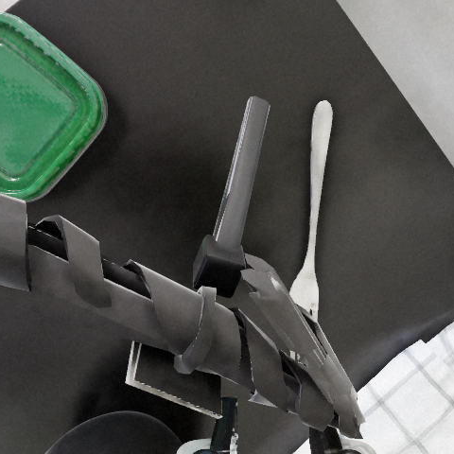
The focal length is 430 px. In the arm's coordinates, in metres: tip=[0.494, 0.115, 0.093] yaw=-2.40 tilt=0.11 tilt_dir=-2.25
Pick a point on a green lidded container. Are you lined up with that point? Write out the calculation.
Green lidded container: pixel (103, 121)
Going straight down, the gripper lands at: (249, 321)
Gap right in the image: about -0.089 m
Gap up in the image: about 0.136 m
Image right, in the arm's axes = (cos(yaw), sin(yaw)) = (cos(-2.40), sin(-2.40)) = (-0.737, -0.675)
Image up, in the arm's axes = (-sin(yaw), cos(yaw)) = (0.675, -0.737)
Move = gap right * image right + gap up * image up = -0.089 * (-0.737, -0.675) + 0.136 * (0.675, -0.737) = (0.157, -0.040) m
Goal = tip + move = (0.494, 0.115) + (0.157, -0.040) = (0.651, 0.075) m
Length of the move = sqrt(0.157^2 + (-0.040)^2) = 0.162 m
Lined up (within 0.02 m)? 0.162 >= 0.02, so no
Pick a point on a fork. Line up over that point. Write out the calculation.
Fork: pixel (305, 284)
Going straight down, the gripper lands at: (249, 321)
Gap right in the image: about 0.040 m
Gap up in the image: about 0.027 m
Image right, in the arm's axes = (cos(yaw), sin(yaw)) = (cos(-2.40), sin(-2.40)) = (-0.737, -0.675)
Image up, in the arm's axes = (-sin(yaw), cos(yaw)) = (0.675, -0.737)
Move = gap right * image right + gap up * image up = 0.040 * (-0.737, -0.675) + 0.027 * (0.675, -0.737) = (-0.011, -0.047) m
Goal = tip + move = (0.494, 0.115) + (-0.011, -0.047) = (0.483, 0.068) m
Length of the move = sqrt((-0.011)^2 + (-0.047)^2) = 0.048 m
Lined up to begin with (within 0.02 m)? 0.048 >= 0.02, so no
